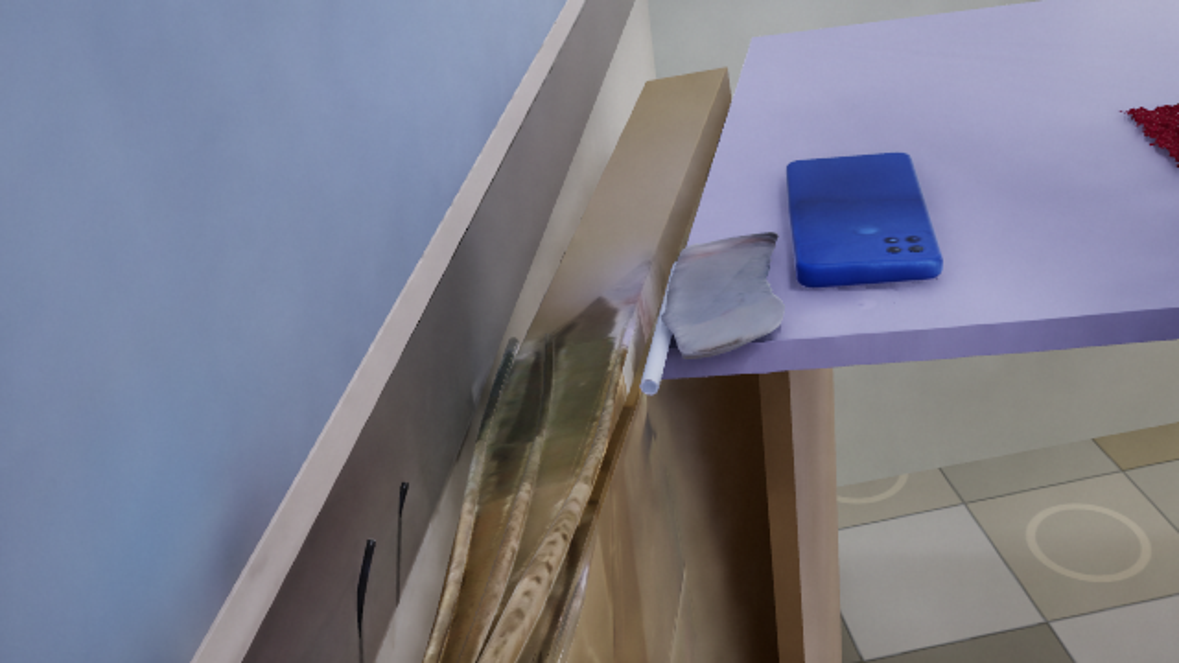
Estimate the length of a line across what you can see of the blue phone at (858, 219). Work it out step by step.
Actual span ≈ 8.2 cm
Endpoints: (790, 225), (930, 214)
Apparent span = sqrt((930 - 790)^2 + (225 - 214)^2) = 140 px
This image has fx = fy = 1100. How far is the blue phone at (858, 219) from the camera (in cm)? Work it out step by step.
Distance = focal length * actual span / apparent span = 1100 * 8.2 / 140 = 64.4 cm
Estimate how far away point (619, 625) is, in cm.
52.0
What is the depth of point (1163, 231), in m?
0.63
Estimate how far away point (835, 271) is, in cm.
61.6
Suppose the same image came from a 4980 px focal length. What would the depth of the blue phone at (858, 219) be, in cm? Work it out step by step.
Distance = focal length * actual span / apparent span = 4980 * 8.2 / 140 = 291.7 cm
